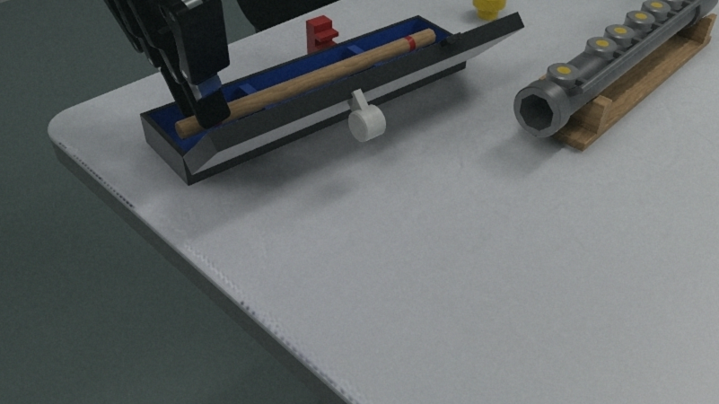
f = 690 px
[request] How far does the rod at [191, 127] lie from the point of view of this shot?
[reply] 46.7 cm.
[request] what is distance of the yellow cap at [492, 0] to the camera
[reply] 62.8 cm.
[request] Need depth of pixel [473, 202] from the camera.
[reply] 44.9 cm.
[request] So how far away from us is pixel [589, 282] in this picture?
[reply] 39.6 cm.
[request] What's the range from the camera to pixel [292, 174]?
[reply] 46.9 cm.
